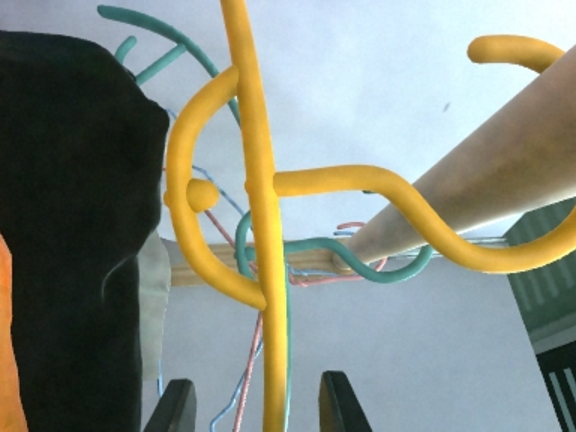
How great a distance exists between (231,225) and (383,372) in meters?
0.384

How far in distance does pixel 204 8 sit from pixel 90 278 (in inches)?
11.46

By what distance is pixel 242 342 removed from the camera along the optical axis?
29.48 inches

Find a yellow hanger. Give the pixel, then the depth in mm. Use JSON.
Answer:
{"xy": [240, 80], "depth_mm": 96}

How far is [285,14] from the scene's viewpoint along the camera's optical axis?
1.223 feet

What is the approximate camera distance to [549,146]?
3.14 inches

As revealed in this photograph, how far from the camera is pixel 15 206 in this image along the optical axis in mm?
161

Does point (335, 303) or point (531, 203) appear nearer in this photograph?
point (531, 203)

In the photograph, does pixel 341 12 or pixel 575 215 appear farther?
pixel 341 12

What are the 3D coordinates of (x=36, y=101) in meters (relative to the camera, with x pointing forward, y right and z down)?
(0.174, -0.115, -0.052)

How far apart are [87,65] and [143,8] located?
18.7 centimetres

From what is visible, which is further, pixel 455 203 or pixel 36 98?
pixel 36 98

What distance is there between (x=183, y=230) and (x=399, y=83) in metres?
0.418

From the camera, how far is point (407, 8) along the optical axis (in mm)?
376

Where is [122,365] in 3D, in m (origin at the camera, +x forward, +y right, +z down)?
(0.185, -0.080, 0.072)

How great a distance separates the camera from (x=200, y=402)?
69.7cm

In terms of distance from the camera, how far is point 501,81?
46.2cm

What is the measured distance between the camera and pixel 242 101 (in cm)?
9.6
